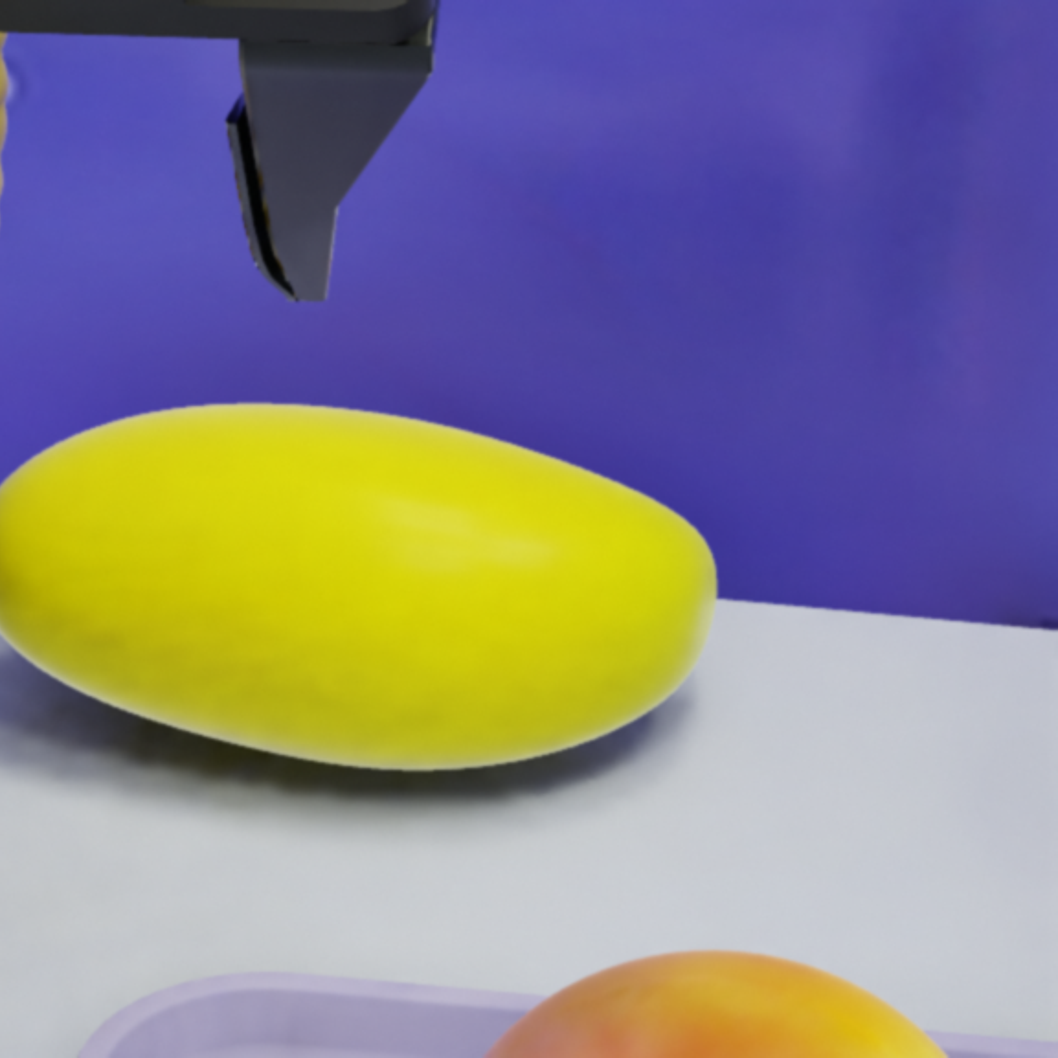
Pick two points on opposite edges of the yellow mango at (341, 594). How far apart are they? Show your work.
Real size ≈ 5.5 cm
Endpoints: (311, 760), (374, 413)
Size in pixels = √((374 - 311)² + (760 - 413)²) = 353 px
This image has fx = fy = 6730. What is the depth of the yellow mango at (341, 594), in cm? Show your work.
Depth = focal length · real size / size in pixels = 6730 · 5.5 / 353 = 104.9 cm
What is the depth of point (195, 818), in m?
1.049
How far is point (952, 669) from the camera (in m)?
1.085
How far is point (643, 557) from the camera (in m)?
1.036
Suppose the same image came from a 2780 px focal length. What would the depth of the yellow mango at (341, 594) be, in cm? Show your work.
Depth = focal length · real size / size in pixels = 2780 · 5.5 / 353 = 43.3 cm
